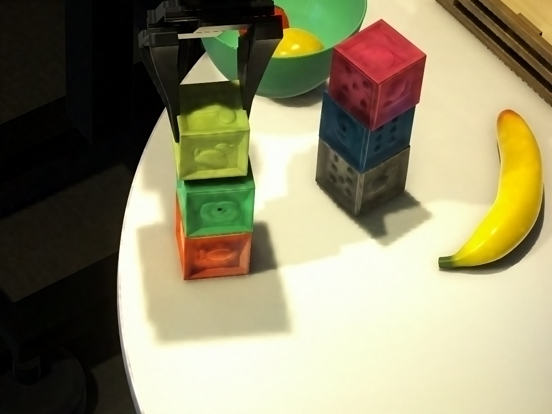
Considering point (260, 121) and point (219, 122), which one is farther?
point (260, 121)

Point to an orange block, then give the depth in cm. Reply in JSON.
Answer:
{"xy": [218, 249], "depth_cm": 163.2}

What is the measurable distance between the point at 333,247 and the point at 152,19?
0.855 ft

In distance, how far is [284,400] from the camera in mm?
1577

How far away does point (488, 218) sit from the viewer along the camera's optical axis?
1675 millimetres

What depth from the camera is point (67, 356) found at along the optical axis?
2.466m

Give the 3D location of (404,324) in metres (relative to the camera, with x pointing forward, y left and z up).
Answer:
(1.634, -0.102, -0.094)

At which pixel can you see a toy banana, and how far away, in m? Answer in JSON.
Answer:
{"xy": [515, 209], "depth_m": 1.674}

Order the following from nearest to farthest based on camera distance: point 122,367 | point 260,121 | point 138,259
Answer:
point 138,259
point 260,121
point 122,367

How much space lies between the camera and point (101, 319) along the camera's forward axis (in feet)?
8.035

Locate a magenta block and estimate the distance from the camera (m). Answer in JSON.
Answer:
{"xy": [385, 71], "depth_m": 1.600}

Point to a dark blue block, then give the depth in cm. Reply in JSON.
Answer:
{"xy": [373, 146], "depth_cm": 166.2}

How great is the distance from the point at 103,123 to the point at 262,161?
0.857m

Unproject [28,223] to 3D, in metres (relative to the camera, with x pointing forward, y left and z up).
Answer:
(2.665, 0.323, -0.021)

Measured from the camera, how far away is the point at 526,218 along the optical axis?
1.678m

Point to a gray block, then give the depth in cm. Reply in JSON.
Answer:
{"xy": [335, 180], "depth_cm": 171.4}

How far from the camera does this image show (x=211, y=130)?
1.537m

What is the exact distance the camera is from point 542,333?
5.368 feet

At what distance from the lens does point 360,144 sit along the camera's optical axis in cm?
165.4

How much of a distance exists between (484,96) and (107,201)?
3.212 ft

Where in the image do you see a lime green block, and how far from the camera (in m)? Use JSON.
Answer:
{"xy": [208, 107], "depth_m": 1.555}

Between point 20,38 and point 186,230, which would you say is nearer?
point 186,230

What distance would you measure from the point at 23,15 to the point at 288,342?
4.651 feet
